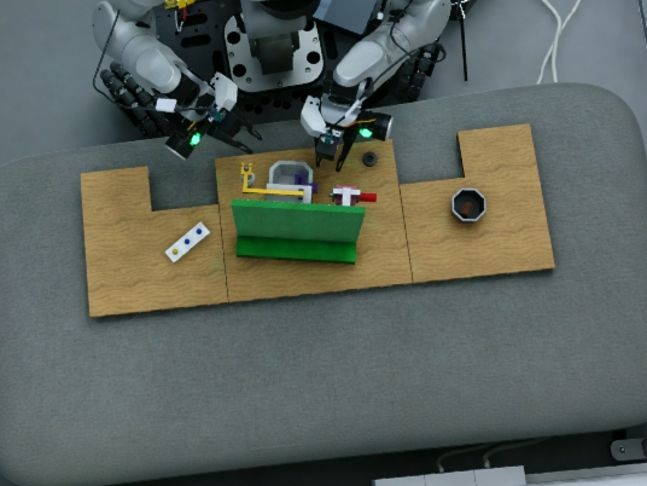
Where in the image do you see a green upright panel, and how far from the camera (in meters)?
[310, 236], 1.774 meters

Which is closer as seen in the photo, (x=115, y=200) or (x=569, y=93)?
(x=115, y=200)

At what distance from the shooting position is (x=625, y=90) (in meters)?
2.290

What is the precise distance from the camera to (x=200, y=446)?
1808mm

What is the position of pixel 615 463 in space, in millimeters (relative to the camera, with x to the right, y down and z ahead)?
(538, 408, 2140)

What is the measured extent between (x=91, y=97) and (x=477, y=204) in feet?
2.864

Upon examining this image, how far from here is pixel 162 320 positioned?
1.810m

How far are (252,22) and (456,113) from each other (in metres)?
0.387

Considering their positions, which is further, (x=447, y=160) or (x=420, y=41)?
(x=447, y=160)

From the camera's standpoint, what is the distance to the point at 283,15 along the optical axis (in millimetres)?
1816

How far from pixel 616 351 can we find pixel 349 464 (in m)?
0.560

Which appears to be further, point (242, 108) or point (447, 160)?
point (242, 108)

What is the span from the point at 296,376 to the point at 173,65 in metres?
0.555

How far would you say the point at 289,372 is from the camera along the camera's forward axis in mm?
1806

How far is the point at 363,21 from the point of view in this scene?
212.5 cm

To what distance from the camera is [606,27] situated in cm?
231.6

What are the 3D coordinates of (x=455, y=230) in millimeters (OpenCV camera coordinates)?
(215, -22, 1836)

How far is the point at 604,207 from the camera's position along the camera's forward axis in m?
1.886
